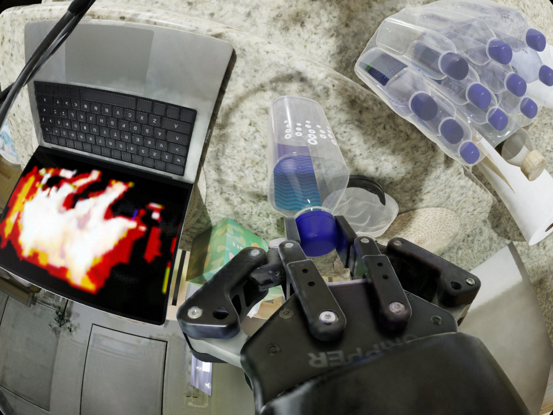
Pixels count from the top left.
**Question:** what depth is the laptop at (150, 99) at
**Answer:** 9.5 inches

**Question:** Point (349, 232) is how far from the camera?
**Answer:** 5.5 inches

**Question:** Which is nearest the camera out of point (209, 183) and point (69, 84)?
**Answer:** Point (69, 84)

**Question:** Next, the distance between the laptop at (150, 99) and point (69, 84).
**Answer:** 5.2 inches

